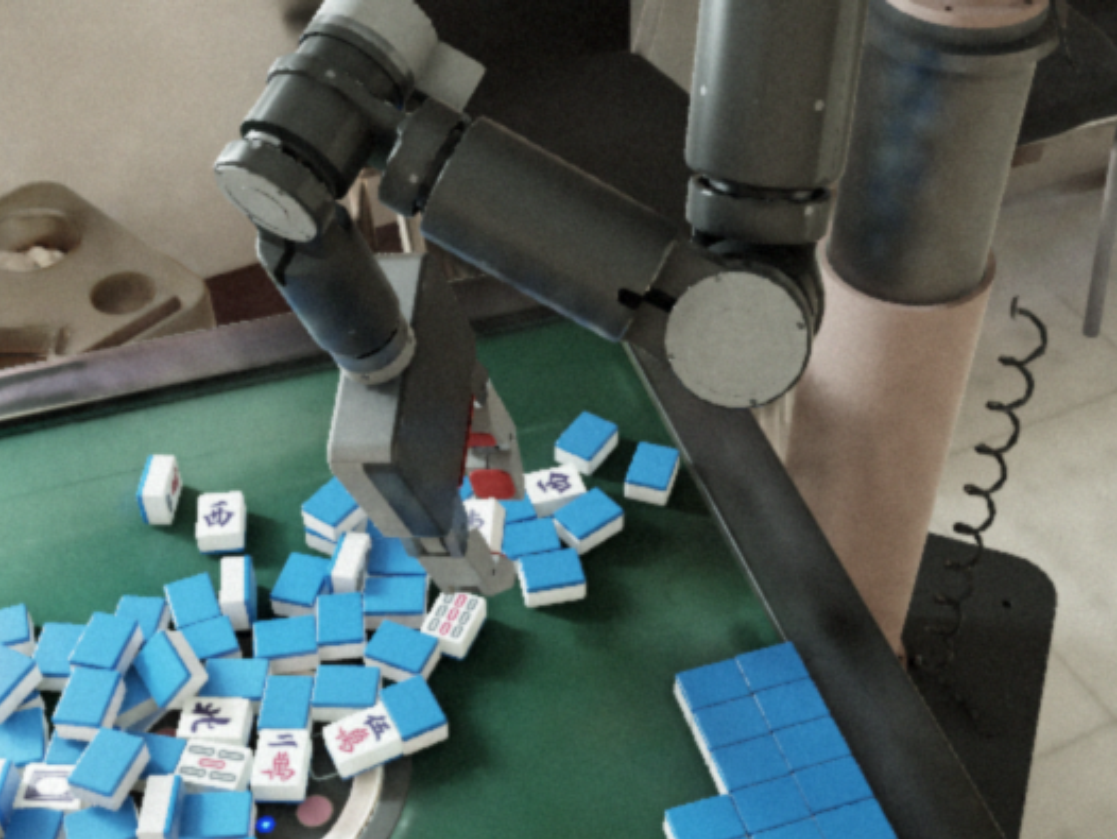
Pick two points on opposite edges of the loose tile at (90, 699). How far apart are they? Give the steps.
Physical span ≈ 5.0 cm
Opposite edges: (75, 738), (103, 669)
Span in pixels = √((103 − 75)² + (738 − 669)²) = 74 px
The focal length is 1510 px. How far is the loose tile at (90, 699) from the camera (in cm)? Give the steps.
Depth = focal length × physical span / span in pixels = 1510 × 5.0 / 74 = 102.0 cm
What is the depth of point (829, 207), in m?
0.766
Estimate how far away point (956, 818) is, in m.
1.009
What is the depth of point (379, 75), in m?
0.731
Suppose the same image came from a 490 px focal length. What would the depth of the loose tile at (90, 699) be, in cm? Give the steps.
Depth = focal length × physical span / span in pixels = 490 × 5.0 / 74 = 33.1 cm
